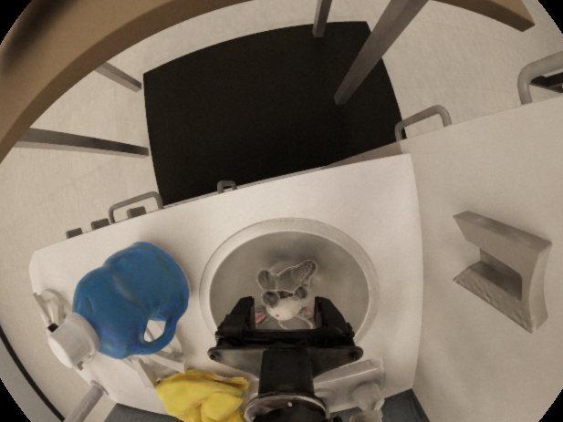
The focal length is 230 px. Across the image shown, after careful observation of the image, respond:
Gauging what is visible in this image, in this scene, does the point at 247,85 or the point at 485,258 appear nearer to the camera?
the point at 485,258

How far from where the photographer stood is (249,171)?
660 millimetres

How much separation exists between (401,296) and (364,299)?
0.04 meters

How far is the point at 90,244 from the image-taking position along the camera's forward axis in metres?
0.18

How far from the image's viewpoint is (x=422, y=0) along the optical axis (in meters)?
0.15

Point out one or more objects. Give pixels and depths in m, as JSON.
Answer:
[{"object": "plush toy", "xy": [282, 289], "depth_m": 0.212}, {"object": "tap handle", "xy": [363, 395], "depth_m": 0.163}, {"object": "door handle", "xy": [442, 109], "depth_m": 0.156}, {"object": "blue detergent bottle", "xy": [111, 287], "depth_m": 0.102}, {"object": "yellow cloth", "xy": [213, 395], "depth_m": 0.164}]

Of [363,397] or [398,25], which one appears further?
[398,25]

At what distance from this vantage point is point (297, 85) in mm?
620

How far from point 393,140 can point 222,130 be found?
21.05 inches

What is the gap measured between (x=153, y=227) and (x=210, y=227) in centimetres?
5.5

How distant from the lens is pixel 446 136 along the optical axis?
0.11 meters

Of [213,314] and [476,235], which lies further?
[213,314]

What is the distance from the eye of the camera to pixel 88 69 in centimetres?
8.0

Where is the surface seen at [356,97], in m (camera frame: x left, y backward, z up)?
(-0.231, -0.621, 0.352)

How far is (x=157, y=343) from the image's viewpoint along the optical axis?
4.48 inches

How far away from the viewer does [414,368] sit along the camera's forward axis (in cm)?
19.5

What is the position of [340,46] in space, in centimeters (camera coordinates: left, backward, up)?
(-19.4, -59.5, 54.5)

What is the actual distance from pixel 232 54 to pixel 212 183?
17.12 inches
